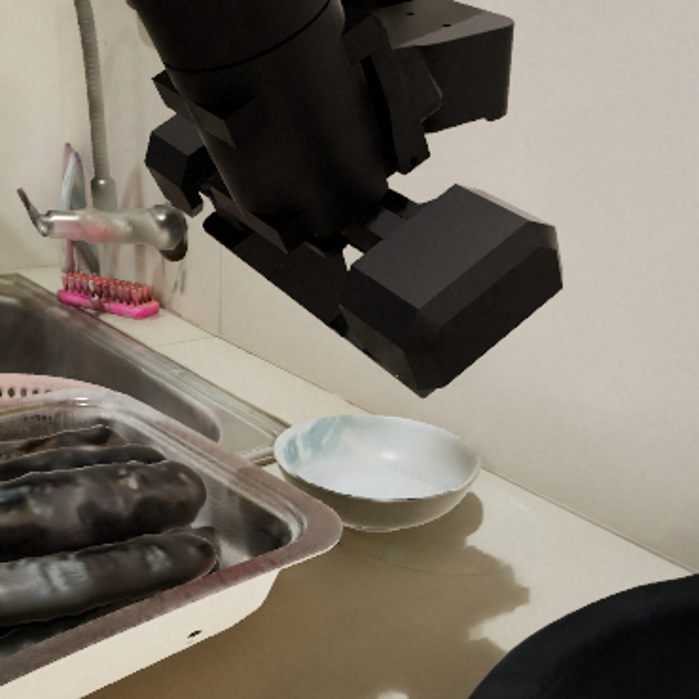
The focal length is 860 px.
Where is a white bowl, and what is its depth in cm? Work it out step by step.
Position in the image: (313, 459)
Edges: (282, 473), (478, 473)
Size in pixels = 478 - 282 = 196 px
Real size ≈ 12.7 cm
Depth = focal length × real size / size in pixels = 860 × 12.7 / 196 = 55.7 cm
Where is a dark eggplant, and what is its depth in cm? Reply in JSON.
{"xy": [10, 582], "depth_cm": 37.2}
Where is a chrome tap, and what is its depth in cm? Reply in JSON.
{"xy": [161, 226], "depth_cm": 88.7}
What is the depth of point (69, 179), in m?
0.957
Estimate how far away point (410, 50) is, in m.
0.277
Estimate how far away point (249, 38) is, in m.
0.238
